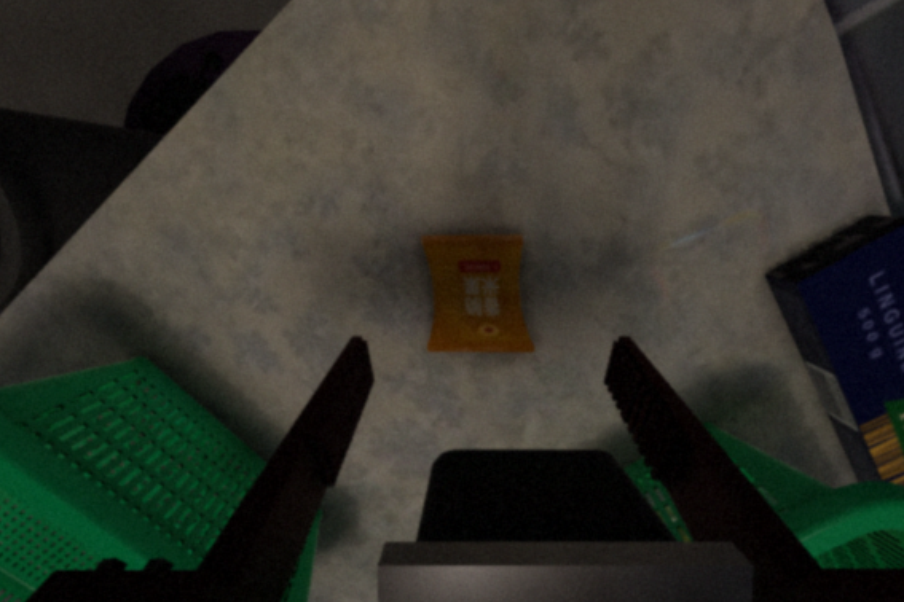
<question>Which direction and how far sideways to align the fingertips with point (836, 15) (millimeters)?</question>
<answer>Approximately 207 mm to the right.</answer>
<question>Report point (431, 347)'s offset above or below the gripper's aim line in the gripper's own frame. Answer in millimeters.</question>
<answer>Move the gripper 52 mm down.</answer>
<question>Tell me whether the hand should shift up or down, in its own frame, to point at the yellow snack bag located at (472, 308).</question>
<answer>It's down in the gripper's frame.</answer>
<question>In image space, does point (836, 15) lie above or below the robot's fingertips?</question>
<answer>Point (836, 15) appears above the robot's fingertips in the 2D image.</answer>
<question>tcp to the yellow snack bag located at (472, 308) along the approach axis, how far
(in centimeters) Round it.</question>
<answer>7 cm forward.</answer>
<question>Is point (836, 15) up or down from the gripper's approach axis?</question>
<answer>Go up.</answer>
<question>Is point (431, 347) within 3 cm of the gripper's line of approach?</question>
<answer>No</answer>
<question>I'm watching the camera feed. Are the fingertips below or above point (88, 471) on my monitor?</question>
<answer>In the camera image, the fingertips are above point (88, 471).</answer>
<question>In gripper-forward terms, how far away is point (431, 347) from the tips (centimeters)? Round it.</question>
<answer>About 7 cm, forward only.</answer>
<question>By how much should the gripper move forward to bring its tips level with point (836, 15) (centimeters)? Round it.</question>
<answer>14 cm more.</answer>
